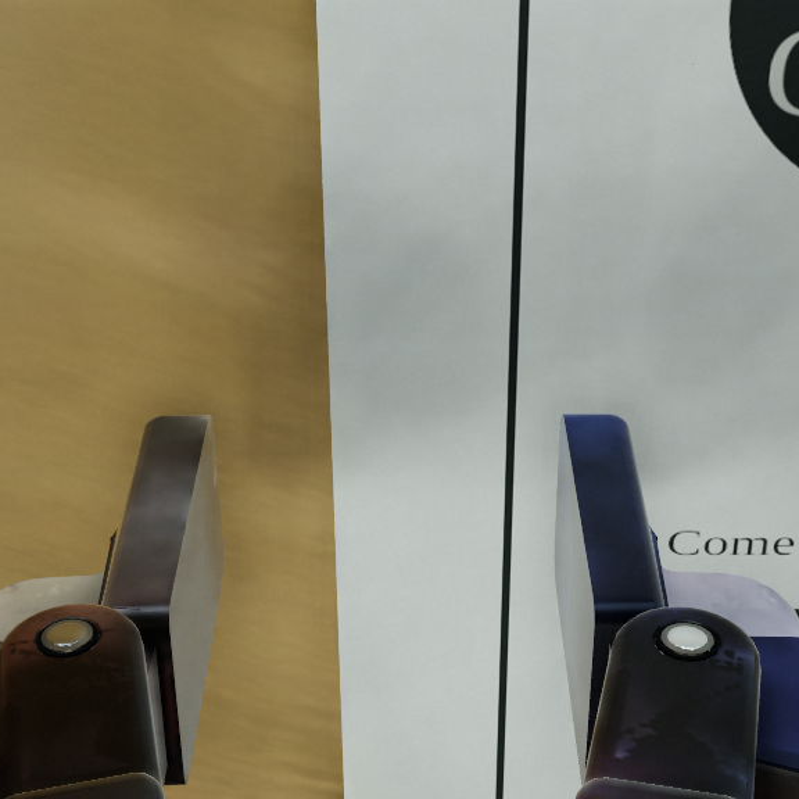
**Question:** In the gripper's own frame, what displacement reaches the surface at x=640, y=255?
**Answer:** 0.028 m right / 0.024 m up / 0.012 m forward

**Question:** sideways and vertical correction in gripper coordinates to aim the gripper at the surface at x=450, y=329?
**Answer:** 0.007 m right / 0.014 m up

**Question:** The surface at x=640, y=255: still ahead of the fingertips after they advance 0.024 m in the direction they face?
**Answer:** no

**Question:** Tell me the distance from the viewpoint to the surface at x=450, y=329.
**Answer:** roughly 0.177 m

